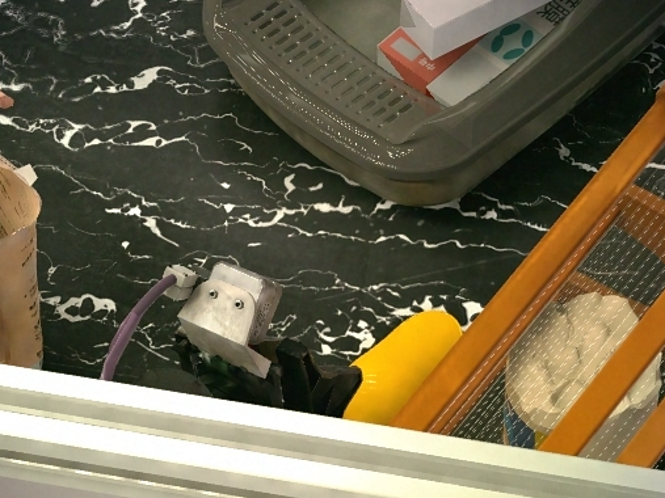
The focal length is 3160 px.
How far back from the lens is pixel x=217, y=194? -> 7.8 feet
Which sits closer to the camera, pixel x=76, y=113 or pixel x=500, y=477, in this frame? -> pixel x=500, y=477
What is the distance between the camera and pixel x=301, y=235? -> 7.7 feet
